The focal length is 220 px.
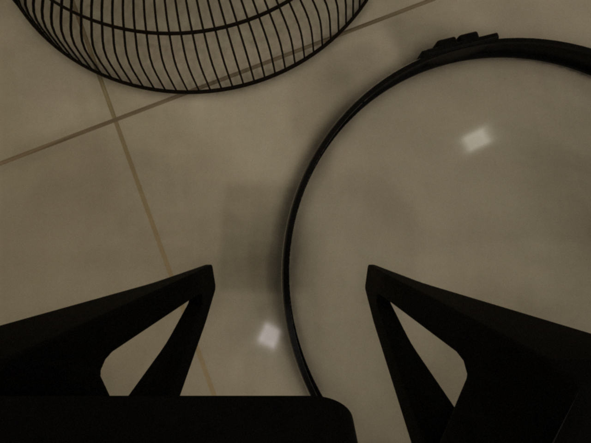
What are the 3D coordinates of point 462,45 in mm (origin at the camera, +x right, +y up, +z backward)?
(116, 122, -154)

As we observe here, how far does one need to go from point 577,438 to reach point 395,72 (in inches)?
7.18

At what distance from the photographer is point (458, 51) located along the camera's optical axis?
0.518 feet

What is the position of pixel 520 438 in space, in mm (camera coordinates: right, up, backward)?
(38, -37, -38)

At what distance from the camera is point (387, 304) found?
0.314 feet

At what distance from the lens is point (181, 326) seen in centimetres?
8.9

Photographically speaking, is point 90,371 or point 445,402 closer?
point 90,371

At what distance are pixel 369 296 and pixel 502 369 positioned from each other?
2.58 inches

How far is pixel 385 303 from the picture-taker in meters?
0.10

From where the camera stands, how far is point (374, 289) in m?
0.10

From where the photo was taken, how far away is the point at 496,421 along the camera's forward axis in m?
0.04

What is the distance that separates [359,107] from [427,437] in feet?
0.58

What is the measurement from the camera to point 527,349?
0.04 meters

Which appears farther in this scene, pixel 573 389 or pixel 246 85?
pixel 246 85

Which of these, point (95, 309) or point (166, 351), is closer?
point (95, 309)

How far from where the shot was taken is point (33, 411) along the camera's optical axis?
0.03 metres
